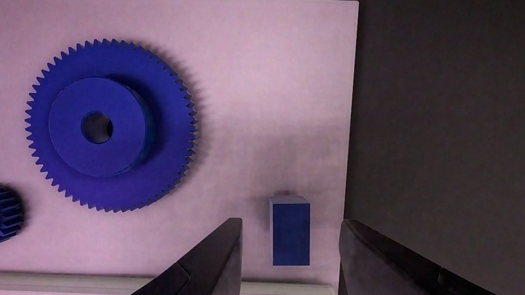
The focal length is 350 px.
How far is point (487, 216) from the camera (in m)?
0.146
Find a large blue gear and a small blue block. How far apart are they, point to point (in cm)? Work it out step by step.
Large blue gear: pixel (83, 114), depth ≈ 11.7 cm
Small blue block: pixel (294, 233), depth ≈ 11.5 cm
Difference across the image ≈ 8.1 cm
Depth difference = 11.7 − 11.5 = 0.2 cm
Straight-line distance = √(difference across the image² + depth difference²) = √(8.1² + 0.2²) = 8.1 cm
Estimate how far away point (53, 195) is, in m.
0.142
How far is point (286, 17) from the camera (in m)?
0.131
